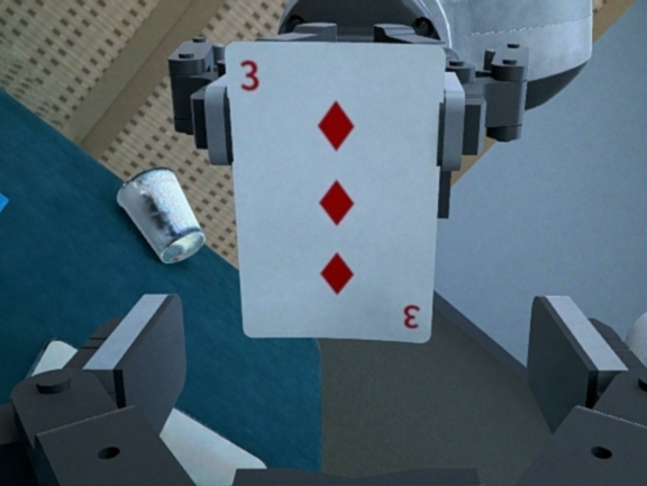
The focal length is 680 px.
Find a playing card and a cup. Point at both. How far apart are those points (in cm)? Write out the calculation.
Playing card: pixel (358, 246), depth: about 19.8 cm
Cup: pixel (144, 192), depth: about 77.3 cm
Difference across the image: about 25.8 cm
Depth difference = 77.3 - 19.8 = 57.5 cm
Straight-line distance = sqrt(difference across the image^2 + depth difference^2) = sqrt(25.8^2 + 57.5^2) = 63.0 cm
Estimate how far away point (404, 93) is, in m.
0.180
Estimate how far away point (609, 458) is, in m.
0.079
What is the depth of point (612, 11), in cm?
108.8
